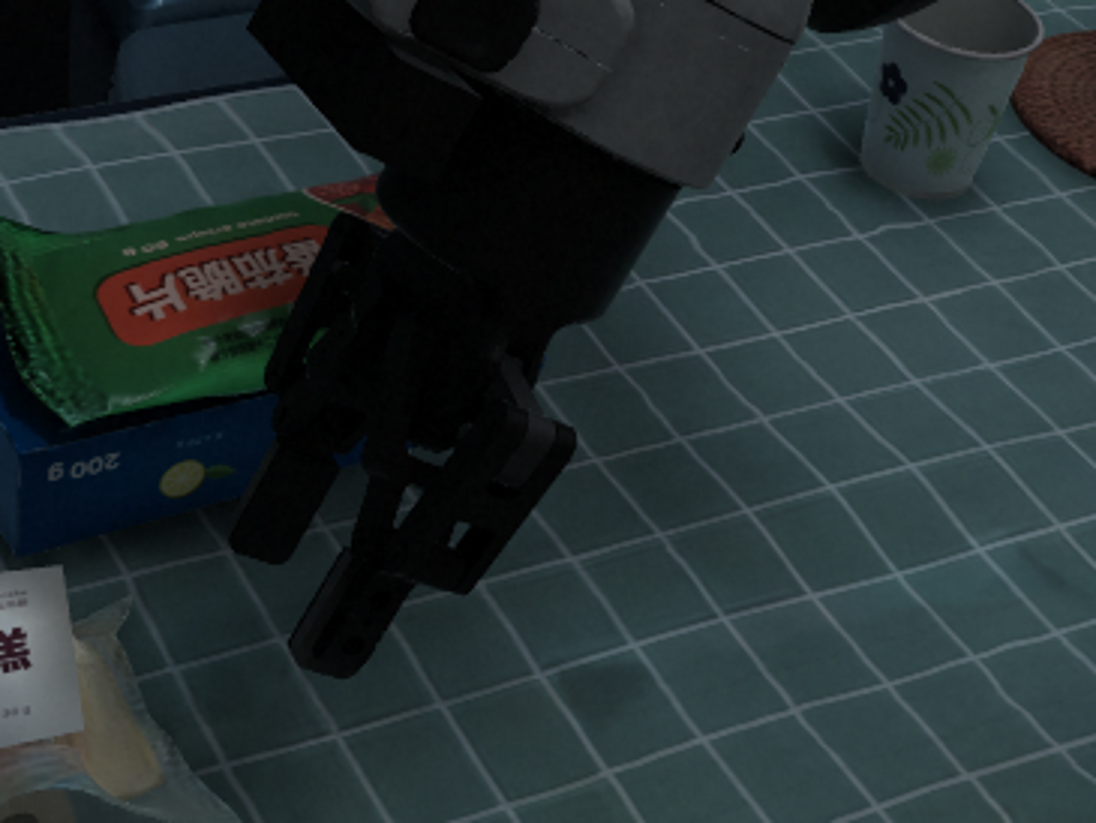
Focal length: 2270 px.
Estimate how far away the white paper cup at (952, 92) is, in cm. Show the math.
Real size ≈ 6.1 cm
Edges: (877, 54), (1000, 117)
Apparent size = sqrt((1000 - 877)^2 + (117 - 54)^2) = 138 px
Depth = focal length * real size / apparent size = 2270 * 6.1 / 138 = 100.3 cm
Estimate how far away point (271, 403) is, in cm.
79.0
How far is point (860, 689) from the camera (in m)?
0.786
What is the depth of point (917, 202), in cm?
102.9
